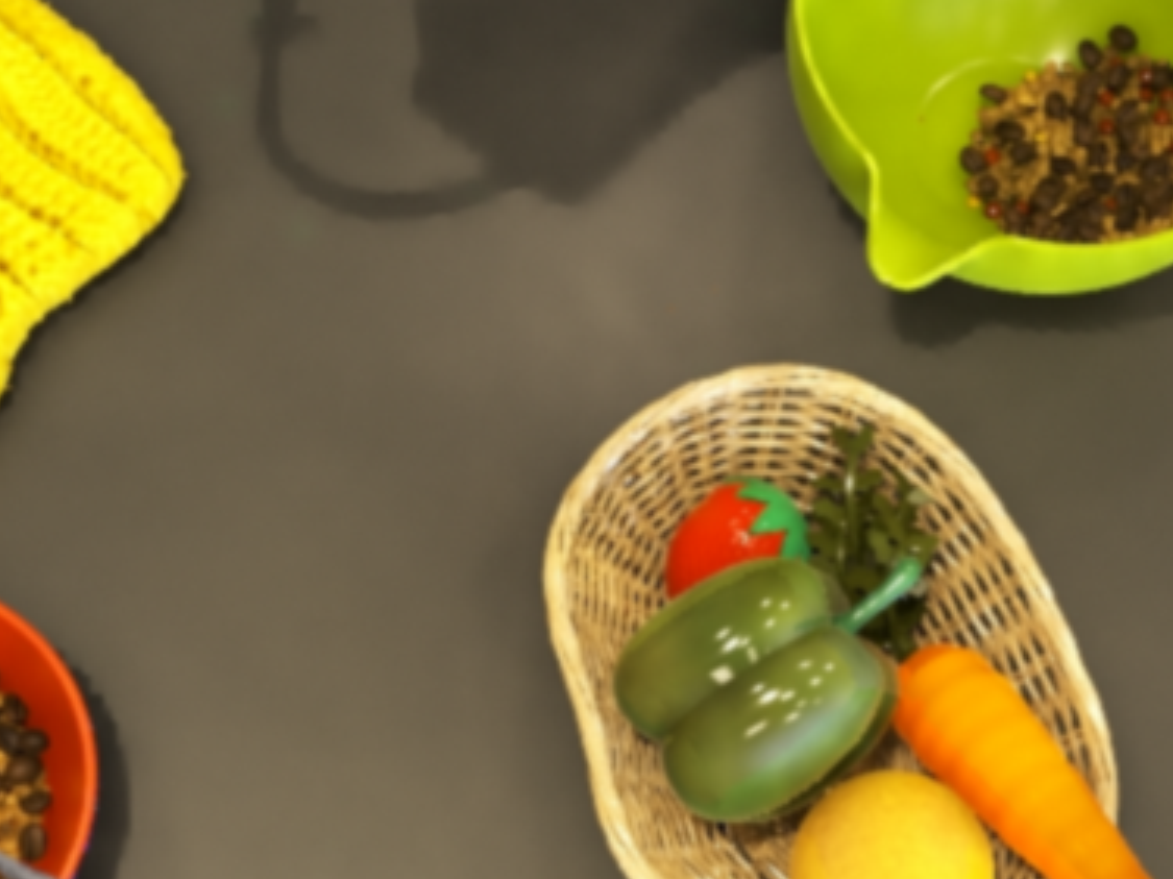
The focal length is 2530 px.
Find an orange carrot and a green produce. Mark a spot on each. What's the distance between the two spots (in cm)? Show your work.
Orange carrot: at (971, 699), depth ≈ 80.9 cm
Green produce: at (742, 696), depth ≈ 77.0 cm
Gap in the image plane ≈ 7.4 cm
Depth gap = 80.9 - 77.0 = 3.9 cm
Distance = √(gap in the image plane² + depth gap²) = √(7.4² + 3.9²) = 8.4 cm
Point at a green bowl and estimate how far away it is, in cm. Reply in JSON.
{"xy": [939, 10], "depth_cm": 95.0}
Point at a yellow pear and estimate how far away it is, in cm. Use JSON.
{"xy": [911, 852], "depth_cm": 77.6}
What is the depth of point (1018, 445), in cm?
90.9
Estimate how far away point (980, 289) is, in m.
0.930
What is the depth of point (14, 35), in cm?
89.0
